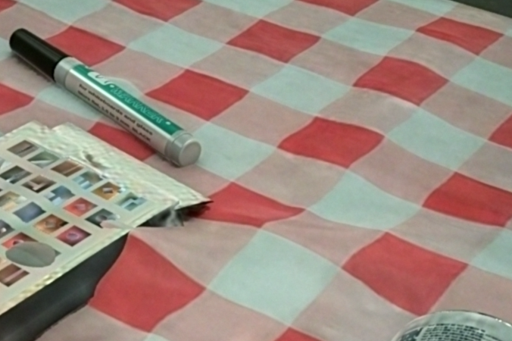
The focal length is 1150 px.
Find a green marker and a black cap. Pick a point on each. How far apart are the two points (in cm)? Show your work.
Green marker: at (69, 73), depth ≈ 59.8 cm
Black cap: at (45, 53), depth ≈ 61.2 cm
Gap across the image ≈ 1.9 cm
Depth gap = 61.2 - 59.8 = 1.4 cm
Total distance = √(gap across the image² + depth gap²) = √(1.9² + 1.4²) = 2.4 cm
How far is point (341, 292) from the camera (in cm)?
48.4
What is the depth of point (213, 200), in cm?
53.2
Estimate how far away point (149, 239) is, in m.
0.491
